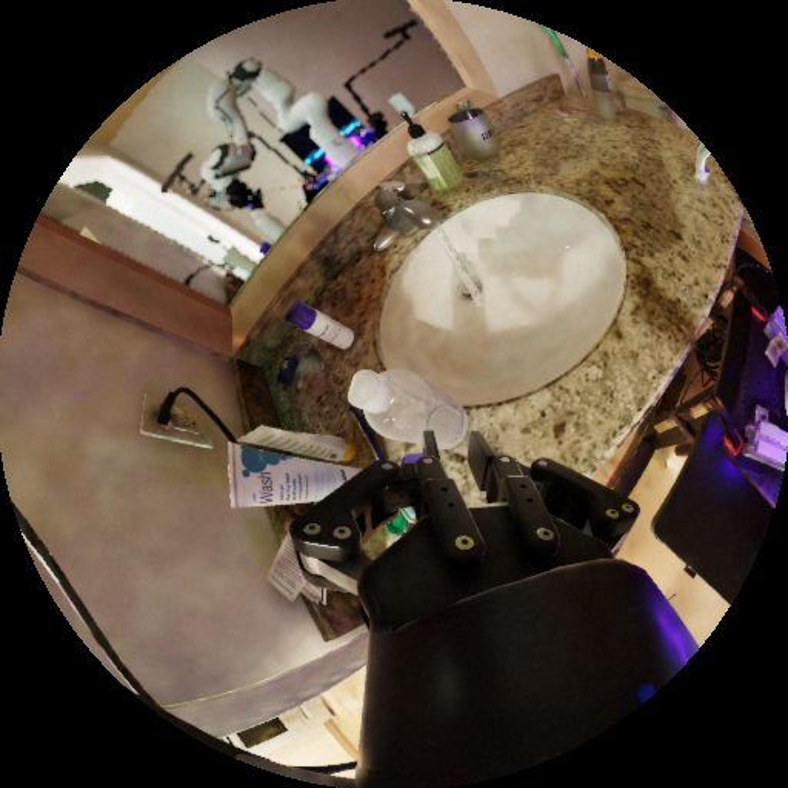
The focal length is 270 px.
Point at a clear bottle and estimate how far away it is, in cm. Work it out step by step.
Pixel: (410, 413)
Endpoints: (405, 441), (431, 385)
Size in pixels = √((431 - 405)² + (441 - 385)²) = 62 px
Physical size ≈ 5.0 cm
Depth = focal length × physical size / size in pixels = 270 × 5.0 / 62 = 21.8 cm
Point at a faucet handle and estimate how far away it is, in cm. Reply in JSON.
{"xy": [385, 193], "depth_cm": 36.8}
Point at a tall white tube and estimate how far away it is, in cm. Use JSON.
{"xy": [254, 476], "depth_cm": 22.2}
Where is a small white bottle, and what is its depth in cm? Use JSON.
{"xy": [327, 327], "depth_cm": 39.3}
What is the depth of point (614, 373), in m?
0.23
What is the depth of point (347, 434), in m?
0.40
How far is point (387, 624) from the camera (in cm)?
4.7
